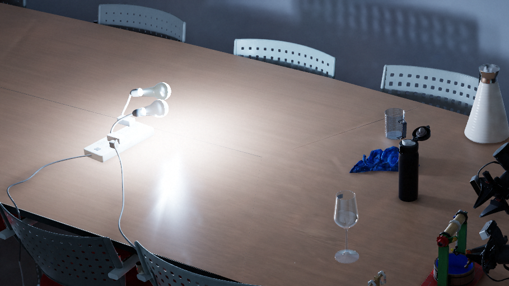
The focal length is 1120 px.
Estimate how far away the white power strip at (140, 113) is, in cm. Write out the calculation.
Actual size: about 37.9 cm
Edge pixels: (101, 162), (166, 83)
Size in the image = sqrt((166 - 101)^2 + (162 - 83)^2) = 102 px
Depth = focal length * actual size / size in the image = 1120 * 37.9 / 102 = 416.2 cm
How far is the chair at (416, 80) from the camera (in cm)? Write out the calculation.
Actual size: about 37.7 cm
Edge pixels: (383, 71), (473, 96)
Size in the image = sqrt((473 - 383)^2 + (96 - 71)^2) = 93 px
Depth = focal length * actual size / size in the image = 1120 * 37.7 / 93 = 454.0 cm
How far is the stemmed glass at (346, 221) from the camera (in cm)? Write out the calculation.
Actual size: about 23.2 cm
Edge pixels: (346, 190), (346, 263)
Size in the image = 263 - 190 = 73 px
Depth = focal length * actual size / size in the image = 1120 * 23.2 / 73 = 355.9 cm
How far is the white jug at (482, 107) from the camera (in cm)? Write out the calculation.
Actual size: about 25.1 cm
Edge pixels: (478, 79), (488, 143)
Size in the image = sqrt((488 - 478)^2 + (143 - 79)^2) = 65 px
Depth = focal length * actual size / size in the image = 1120 * 25.1 / 65 = 432.5 cm
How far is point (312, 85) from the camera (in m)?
4.574
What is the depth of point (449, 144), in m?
4.088
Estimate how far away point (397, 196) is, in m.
3.778
